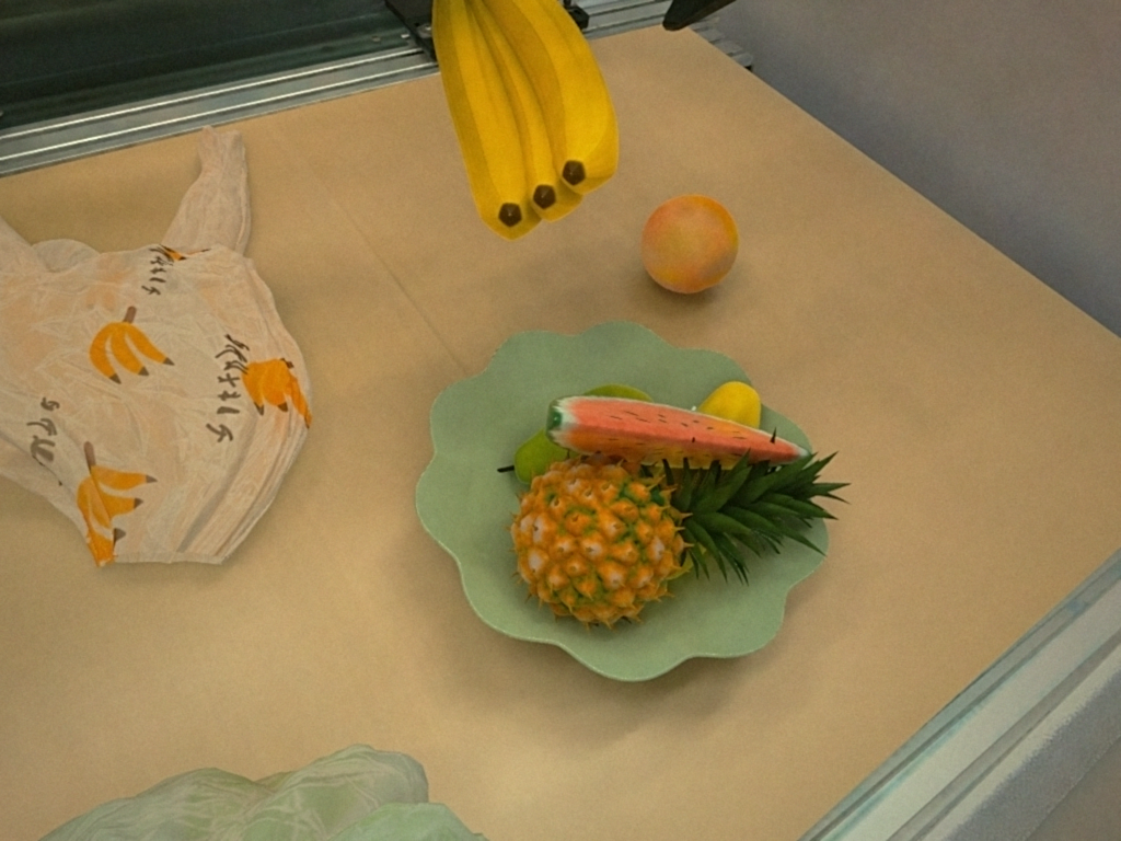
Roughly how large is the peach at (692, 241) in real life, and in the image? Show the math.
Physical span ≈ 7.5 cm
Opposite edges: (645, 265), (734, 221)
Apparent span = √((734 − 645)² + (265 − 221)²) = 99 px
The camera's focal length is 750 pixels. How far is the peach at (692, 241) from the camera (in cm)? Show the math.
Depth = focal length × physical span ÷ apparent span = 750 × 7.5 ÷ 99 = 56.8 cm
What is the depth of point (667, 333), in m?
0.593
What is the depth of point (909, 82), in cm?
77.4
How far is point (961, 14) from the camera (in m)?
0.707
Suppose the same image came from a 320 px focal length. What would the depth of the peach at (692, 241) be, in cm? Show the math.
Depth = focal length × physical span ÷ apparent span = 320 × 7.5 ÷ 99 = 24.2 cm
